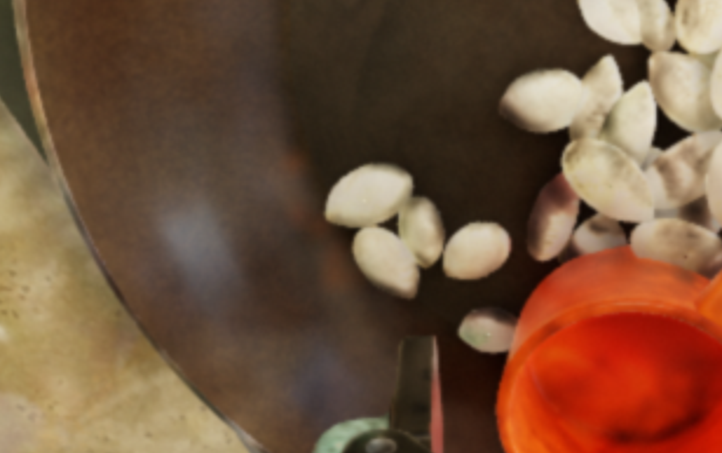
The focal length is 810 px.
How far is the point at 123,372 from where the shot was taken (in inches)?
13.06

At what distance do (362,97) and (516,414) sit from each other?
0.073 metres

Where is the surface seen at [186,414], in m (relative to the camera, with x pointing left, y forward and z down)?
(0.069, 0.335, 0.076)

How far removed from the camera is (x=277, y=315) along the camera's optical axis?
185mm

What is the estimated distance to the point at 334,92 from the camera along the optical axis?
6.80 inches

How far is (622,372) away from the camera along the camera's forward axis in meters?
0.178

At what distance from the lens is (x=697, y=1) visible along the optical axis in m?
0.137

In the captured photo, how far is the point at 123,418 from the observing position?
34.7 cm

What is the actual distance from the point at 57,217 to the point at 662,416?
215mm

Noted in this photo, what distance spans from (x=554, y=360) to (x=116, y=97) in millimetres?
106

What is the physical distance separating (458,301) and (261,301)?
45 mm

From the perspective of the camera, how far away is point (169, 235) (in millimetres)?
171

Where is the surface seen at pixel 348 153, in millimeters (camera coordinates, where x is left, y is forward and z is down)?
(2, 179, -15)

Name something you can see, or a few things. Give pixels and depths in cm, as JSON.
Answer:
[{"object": "measuring cup", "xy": [603, 369], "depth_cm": 17.9}]

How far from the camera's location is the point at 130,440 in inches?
13.89
